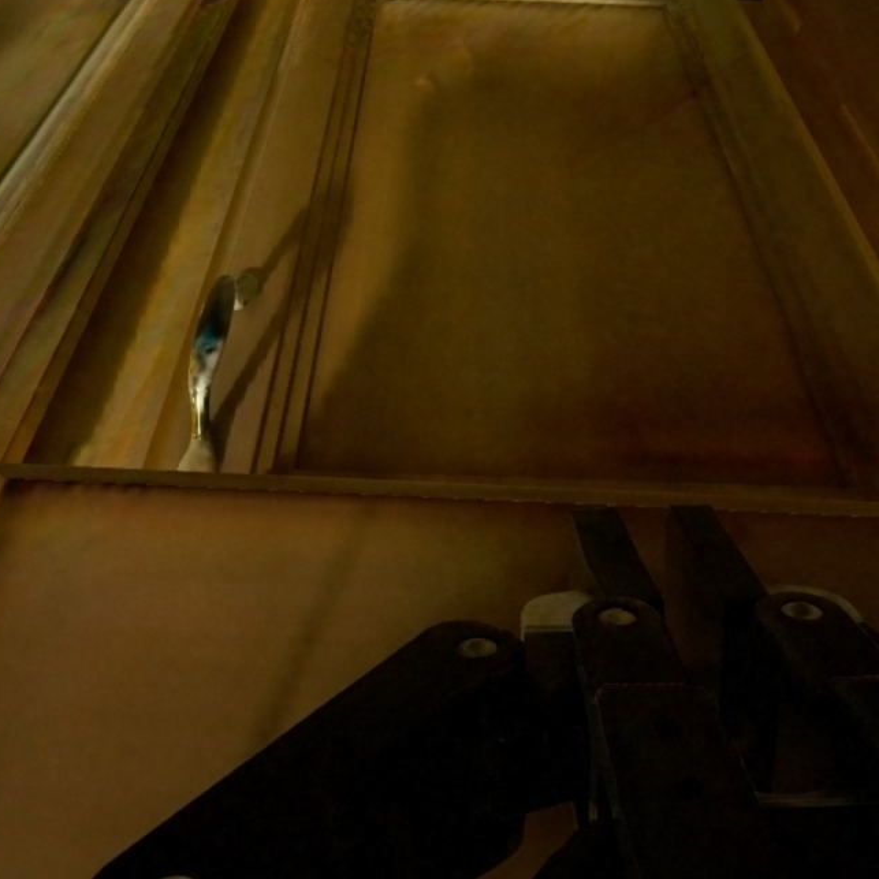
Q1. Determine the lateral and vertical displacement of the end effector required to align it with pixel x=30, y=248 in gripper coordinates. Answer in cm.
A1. Move the gripper 20.9 centimeters to the left and 2.1 centimeters up.

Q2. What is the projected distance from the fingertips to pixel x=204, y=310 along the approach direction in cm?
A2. 20.5 centimeters from the fingertips.

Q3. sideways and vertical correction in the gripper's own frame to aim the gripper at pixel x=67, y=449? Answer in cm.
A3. To center pixel x=67, y=449 on the tool axis, the gripper moves 17.5 centimeters to the left and 4.6 centimeters down.

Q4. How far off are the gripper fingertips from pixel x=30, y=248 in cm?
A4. Approximately 34.2 centimeters.

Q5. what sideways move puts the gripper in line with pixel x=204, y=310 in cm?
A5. Approximately 12.1 centimeters to the left.

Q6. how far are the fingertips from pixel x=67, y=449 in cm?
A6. My estimate: 26.8 centimeters.

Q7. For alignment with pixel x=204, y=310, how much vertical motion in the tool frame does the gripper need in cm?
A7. Around 0.6 centimeters up, I think.

